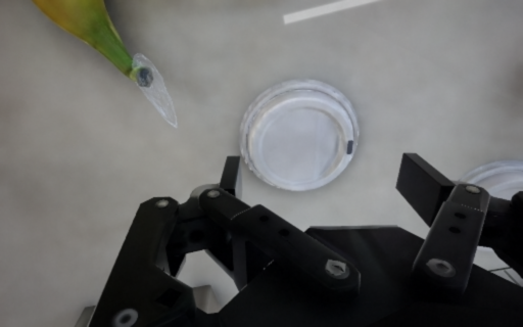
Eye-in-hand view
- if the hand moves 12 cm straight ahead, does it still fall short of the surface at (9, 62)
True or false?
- false
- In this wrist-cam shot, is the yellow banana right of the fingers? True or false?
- false
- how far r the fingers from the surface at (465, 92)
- 13.6 cm
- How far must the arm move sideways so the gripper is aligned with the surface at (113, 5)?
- left 12.4 cm
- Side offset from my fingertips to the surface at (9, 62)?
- left 20.1 cm
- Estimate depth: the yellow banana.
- 16.3 cm
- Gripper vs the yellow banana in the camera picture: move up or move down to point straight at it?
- up
